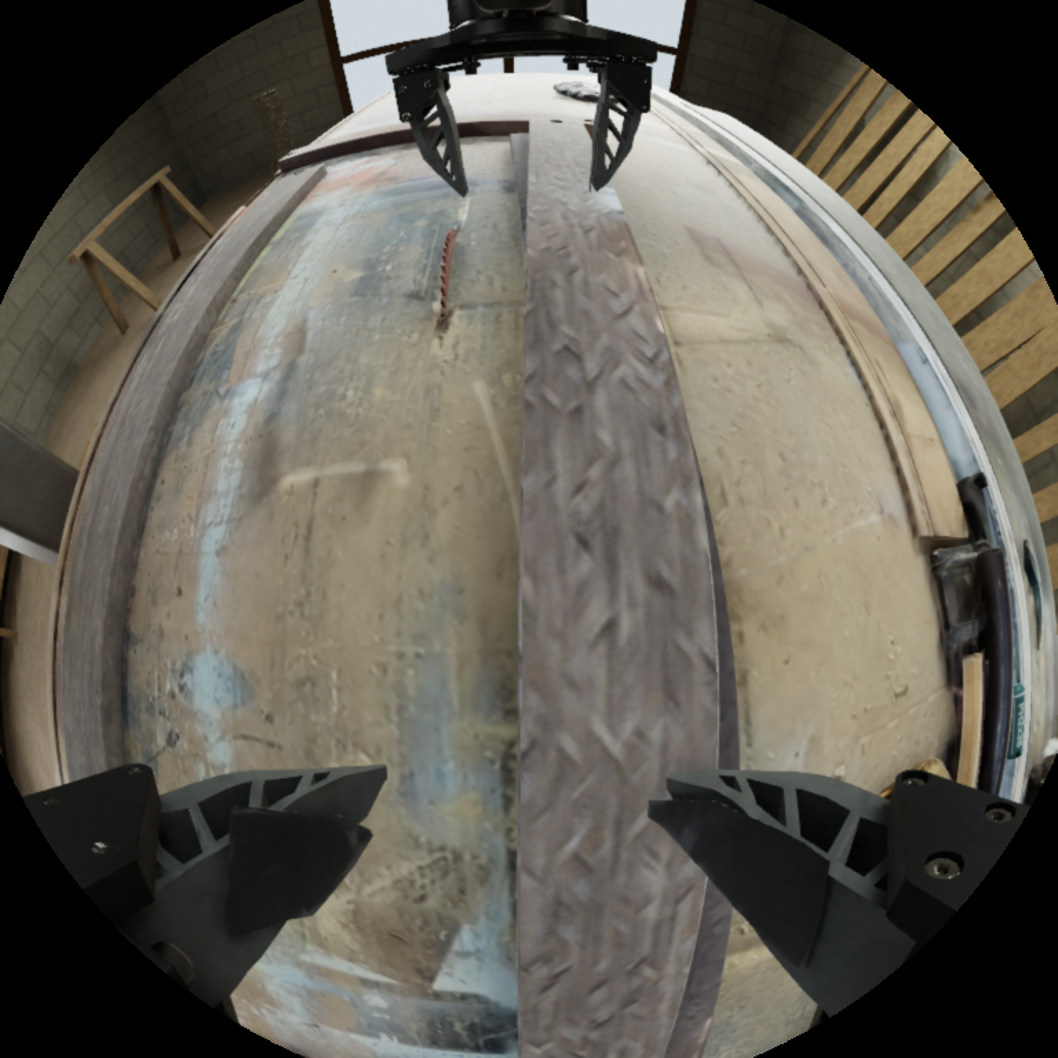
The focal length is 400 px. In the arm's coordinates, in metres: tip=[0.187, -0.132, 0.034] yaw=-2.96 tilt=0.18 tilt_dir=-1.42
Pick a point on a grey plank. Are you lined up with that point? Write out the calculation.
Grey plank: pixel (595, 725)
Where the gripper would land: (521, 779)
Offset right in the image ≈ 0.024 m
Offset up in the image ≈ 0.018 m
Image right, in the arm's axes = (cos(yaw), sin(yaw)) = (cos(-2.96), sin(-2.96)) = (-0.984, -0.181)
Image up, in the arm's axes = (-sin(yaw), cos(yaw)) = (0.181, -0.984)
Move = offset right × image right + offset up × image up = 0.024 × (-0.984, -0.181) + 0.018 × (0.181, -0.984) = (-0.020, -0.022) m
Target = tip + move = (0.187, -0.132) + (-0.020, -0.022) = (0.167, -0.154) m
Length of the move = √((-0.020)² + (-0.022)²) = 0.030 m
Lined up (within 0.02 m)? 0.030 ≥ 0.02, so no
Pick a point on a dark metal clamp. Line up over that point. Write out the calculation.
Dark metal clamp: pixel (960, 595)
Where the gripper would land: (521, 779)
Offset right in the image ≈ 0.308 m
Offset up in the image ≈ 0.046 m
Image right, in the arm's axes = (cos(yaw), sin(yaw)) = (cos(-2.96), sin(-2.96)) = (-0.984, -0.181)
Image up, in the arm's axes = (-sin(yaw), cos(yaw)) = (0.181, -0.984)
Move = offset right × image right + offset up × image up = 0.308 × (-0.984, -0.181) + 0.046 × (0.181, -0.984) = (-0.295, -0.101) m
Target = tip + move = (0.187, -0.132) + (-0.295, -0.101) = (-0.108, -0.233) m
Length of the move = √((-0.295)² + (-0.101)²) = 0.312 m
Lined up before moving (within 0.02 m)? 0.312 ≥ 0.02, so no
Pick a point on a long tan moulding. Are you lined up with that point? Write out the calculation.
Long tan moulding: pixel (947, 513)
Where the gripper would land: (521, 779)
Offset right in the image ≈ 0.311 m
Offset up in the image ≈ 0.108 m
Image right, in the arm's axes = (cos(yaw), sin(yaw)) = (cos(-2.96), sin(-2.96)) = (-0.984, -0.181)
Image up, in the arm's axes = (-sin(yaw), cos(yaw)) = (0.181, -0.984)
Move = offset right × image right + offset up × image up = 0.311 × (-0.984, -0.181) + 0.108 × (0.181, -0.984) = (-0.286, -0.163) m
Target = tip + move = (0.187, -0.132) + (-0.286, -0.163) = (-0.099, -0.295) m
Length of the move = √((-0.286)² + (-0.163)²) = 0.329 m
Lined up (within 0.02 m)? 0.329 ≥ 0.02, so no
